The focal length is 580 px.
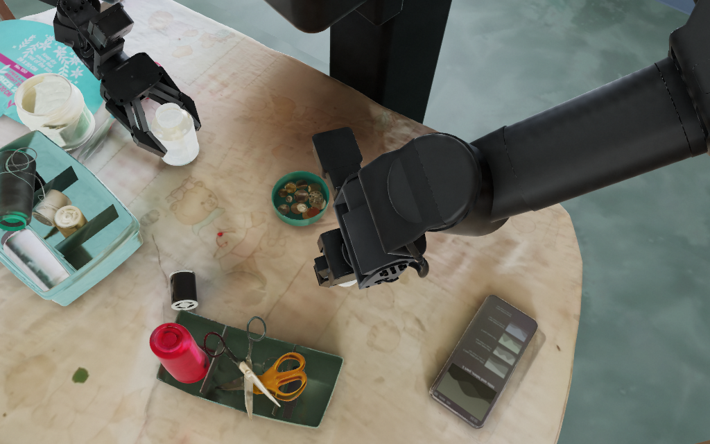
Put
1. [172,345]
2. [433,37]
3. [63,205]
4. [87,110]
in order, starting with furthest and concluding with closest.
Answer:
[433,37]
[87,110]
[63,205]
[172,345]

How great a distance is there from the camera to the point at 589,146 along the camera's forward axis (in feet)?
1.41

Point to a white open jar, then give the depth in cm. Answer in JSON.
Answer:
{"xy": [49, 114], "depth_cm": 82.1}

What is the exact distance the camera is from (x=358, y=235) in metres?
0.54

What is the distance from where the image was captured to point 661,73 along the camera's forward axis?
1.356 feet

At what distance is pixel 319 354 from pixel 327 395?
0.168 ft

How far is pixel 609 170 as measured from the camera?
43.6cm

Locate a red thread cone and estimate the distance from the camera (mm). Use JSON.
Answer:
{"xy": [184, 362], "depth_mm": 654}

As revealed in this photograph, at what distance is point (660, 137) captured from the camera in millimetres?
413

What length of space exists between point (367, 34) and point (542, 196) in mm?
642

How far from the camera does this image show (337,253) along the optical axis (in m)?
0.63

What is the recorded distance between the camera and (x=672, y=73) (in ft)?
1.34

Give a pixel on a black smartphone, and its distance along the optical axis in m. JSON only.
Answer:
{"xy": [489, 370], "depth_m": 0.748}

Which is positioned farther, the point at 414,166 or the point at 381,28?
the point at 381,28

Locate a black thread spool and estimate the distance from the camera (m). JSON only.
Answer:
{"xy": [178, 291], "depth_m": 0.757}

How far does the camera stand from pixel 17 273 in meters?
0.72

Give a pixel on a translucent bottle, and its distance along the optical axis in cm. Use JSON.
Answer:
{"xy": [172, 121], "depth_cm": 81.0}

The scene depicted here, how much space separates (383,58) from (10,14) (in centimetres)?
89.6

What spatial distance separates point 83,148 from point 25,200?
145 mm

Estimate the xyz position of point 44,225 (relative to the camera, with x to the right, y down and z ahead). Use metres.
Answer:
(-0.441, 0.005, 0.826)

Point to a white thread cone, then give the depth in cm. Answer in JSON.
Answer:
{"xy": [37, 267], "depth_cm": 75.3}

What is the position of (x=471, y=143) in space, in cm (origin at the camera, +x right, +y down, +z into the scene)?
(9.9, -6.7, 49.3)

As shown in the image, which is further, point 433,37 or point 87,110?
point 433,37
